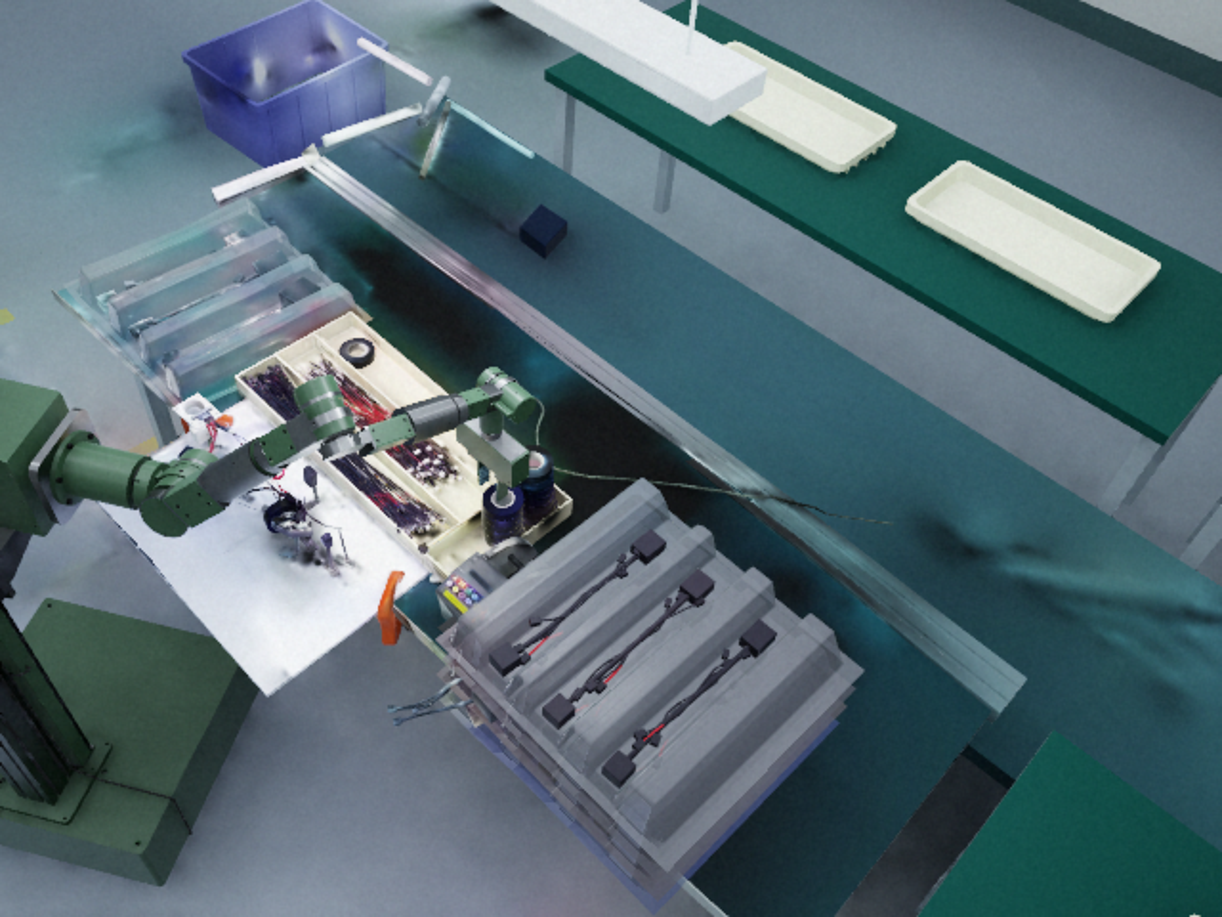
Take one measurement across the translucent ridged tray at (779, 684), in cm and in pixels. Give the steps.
True size ~ 49.4 cm
Opposite edges: (548, 549), (767, 768)
Size in the image = sqrt((767 - 548)**2 + (768 - 549)**2) = 310 px
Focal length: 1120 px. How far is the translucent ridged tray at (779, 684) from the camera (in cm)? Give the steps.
Distance from the camera = focal length * true size / size in the image = 1120 * 49.4 / 310 = 178.5 cm
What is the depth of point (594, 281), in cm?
297.9
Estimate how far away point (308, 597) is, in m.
2.069
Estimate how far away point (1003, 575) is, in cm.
245.2
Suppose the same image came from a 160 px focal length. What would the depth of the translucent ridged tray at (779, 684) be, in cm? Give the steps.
Distance from the camera = focal length * true size / size in the image = 160 * 49.4 / 310 = 25.5 cm
